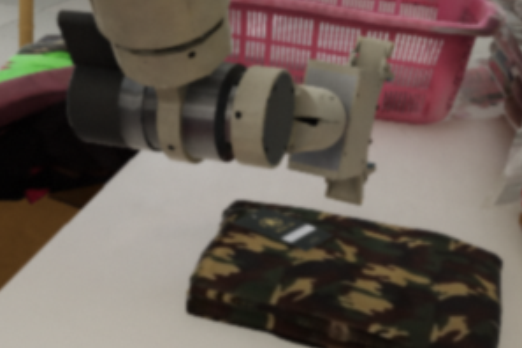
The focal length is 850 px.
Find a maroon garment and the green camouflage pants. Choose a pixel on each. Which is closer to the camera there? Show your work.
Maroon garment: pixel (37, 92), depth ≈ 109.2 cm
Green camouflage pants: pixel (261, 250), depth ≈ 79.8 cm
Comparison: 79.8 < 109.2
Closer to the camera: green camouflage pants
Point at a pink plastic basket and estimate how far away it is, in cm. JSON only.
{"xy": [473, 16], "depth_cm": 144.4}
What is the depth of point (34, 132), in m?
1.09
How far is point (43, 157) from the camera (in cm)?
108.3
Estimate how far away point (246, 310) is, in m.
0.72
